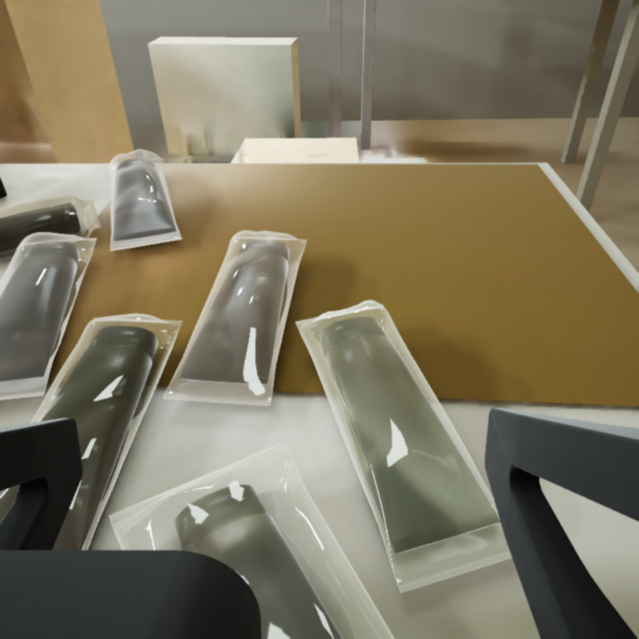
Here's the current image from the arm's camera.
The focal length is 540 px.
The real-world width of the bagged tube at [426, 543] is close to 52 millimeters.
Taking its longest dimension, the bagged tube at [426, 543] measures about 151 millimeters.
